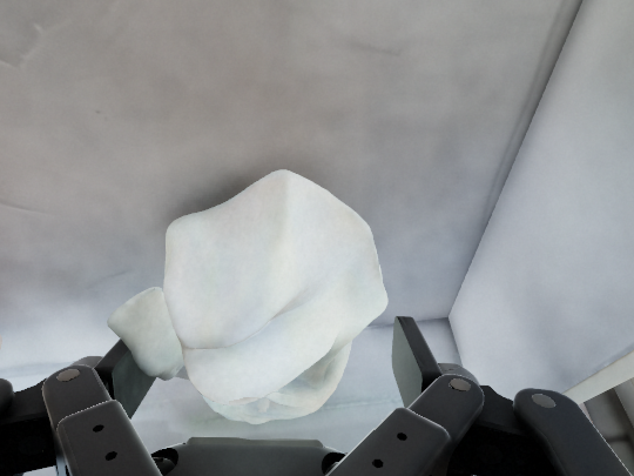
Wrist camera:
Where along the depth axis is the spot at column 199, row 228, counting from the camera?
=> Around 12.9 centimeters.
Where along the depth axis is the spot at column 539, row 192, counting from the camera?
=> Around 12.9 centimeters.
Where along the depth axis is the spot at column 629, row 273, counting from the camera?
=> Around 9.5 centimeters.
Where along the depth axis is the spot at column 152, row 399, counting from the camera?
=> Around 24.8 centimeters.
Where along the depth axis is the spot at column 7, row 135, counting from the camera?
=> Around 11.3 centimeters.
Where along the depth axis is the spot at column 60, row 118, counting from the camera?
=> Around 11.0 centimeters.
